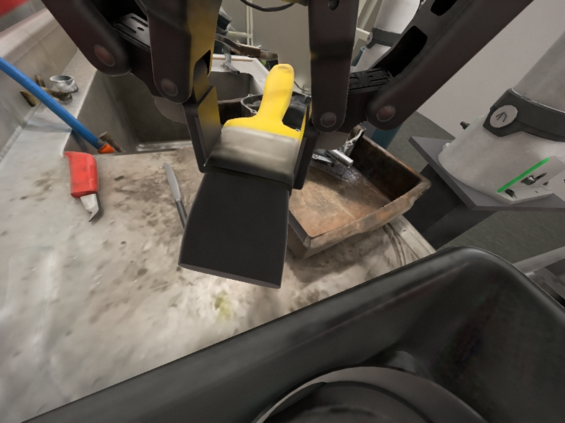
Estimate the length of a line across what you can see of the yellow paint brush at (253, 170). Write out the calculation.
True size ≈ 4.2 cm
Opposite edges: (205, 162), (293, 178)
Apparent size = √((293 − 205)² + (178 − 162)²) = 89 px
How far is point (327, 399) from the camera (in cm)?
19.3
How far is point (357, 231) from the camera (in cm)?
25.1
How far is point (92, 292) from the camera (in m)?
0.23
